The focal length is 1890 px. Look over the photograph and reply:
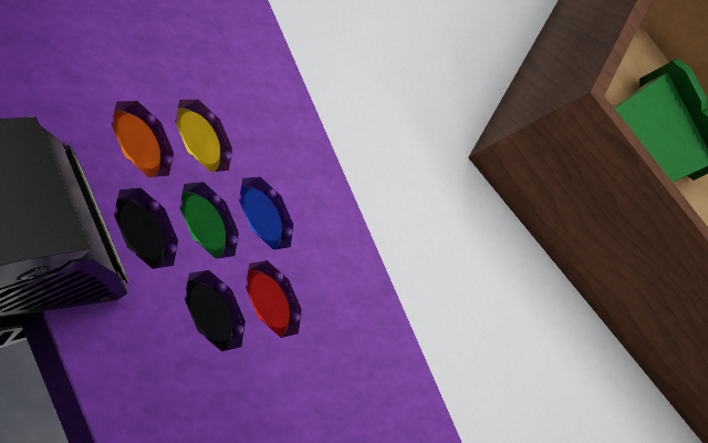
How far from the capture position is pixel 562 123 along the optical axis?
1.879ft

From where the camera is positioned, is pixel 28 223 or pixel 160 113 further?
pixel 160 113

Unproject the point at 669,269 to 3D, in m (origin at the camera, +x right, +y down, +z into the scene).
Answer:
(0.098, 0.015, 0.590)

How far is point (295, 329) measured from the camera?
1.345 feet

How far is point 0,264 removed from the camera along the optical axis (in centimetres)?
29.6

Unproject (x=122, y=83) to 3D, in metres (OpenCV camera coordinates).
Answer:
(-0.048, -0.029, 0.396)

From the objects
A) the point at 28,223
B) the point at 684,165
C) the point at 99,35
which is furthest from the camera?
the point at 684,165

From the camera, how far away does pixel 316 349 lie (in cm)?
41.1

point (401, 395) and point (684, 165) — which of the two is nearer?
point (401, 395)

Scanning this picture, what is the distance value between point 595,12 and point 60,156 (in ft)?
1.067

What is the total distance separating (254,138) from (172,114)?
0.094ft

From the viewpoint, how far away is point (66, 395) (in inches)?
13.45

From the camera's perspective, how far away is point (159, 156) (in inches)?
15.63

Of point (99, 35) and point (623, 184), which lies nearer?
point (99, 35)

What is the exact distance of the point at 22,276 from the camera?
30.9cm

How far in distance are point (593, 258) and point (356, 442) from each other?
20.8 centimetres

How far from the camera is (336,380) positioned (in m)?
0.412

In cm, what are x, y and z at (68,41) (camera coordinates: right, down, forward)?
(-5.8, -3.7, 38.7)

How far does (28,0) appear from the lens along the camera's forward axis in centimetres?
38.2

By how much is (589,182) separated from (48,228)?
0.301 m

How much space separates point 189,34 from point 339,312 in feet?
0.232

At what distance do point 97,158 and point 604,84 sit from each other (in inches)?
9.15

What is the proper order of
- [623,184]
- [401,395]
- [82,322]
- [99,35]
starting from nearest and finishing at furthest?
[82,322], [99,35], [401,395], [623,184]
